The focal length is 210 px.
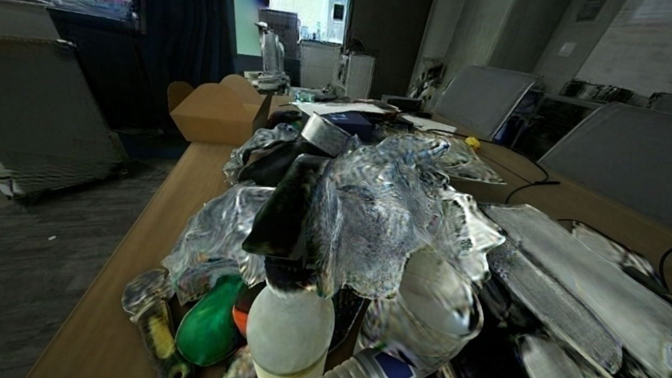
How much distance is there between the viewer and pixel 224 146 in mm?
640

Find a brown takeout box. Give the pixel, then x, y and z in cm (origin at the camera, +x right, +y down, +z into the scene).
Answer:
[213, 110], at (-34.0, -21.6, 58.5)

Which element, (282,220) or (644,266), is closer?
(282,220)

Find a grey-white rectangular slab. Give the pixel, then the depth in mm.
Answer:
(549, 301), 282 mm

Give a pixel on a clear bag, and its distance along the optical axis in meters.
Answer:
[353,242], 0.247 meters

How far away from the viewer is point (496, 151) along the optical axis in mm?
877

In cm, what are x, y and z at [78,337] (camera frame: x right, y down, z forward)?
(-28.2, 16.3, 22.9)

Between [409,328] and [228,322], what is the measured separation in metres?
0.20

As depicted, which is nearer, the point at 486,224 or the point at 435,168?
the point at 486,224

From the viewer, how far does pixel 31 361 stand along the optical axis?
71.4 cm

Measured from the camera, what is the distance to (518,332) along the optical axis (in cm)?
26.2

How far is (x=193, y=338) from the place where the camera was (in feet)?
0.71

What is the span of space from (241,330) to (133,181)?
194.5cm

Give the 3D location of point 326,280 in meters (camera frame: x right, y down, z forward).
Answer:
(-0.006, 0.055, 0.126)

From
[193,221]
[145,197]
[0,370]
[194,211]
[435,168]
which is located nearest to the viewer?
[193,221]

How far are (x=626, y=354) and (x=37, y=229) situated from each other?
2.15 m

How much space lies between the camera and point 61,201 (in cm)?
131.7

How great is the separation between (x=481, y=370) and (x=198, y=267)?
1.072ft

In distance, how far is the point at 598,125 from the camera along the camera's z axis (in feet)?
2.51

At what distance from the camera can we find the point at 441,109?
1296 mm
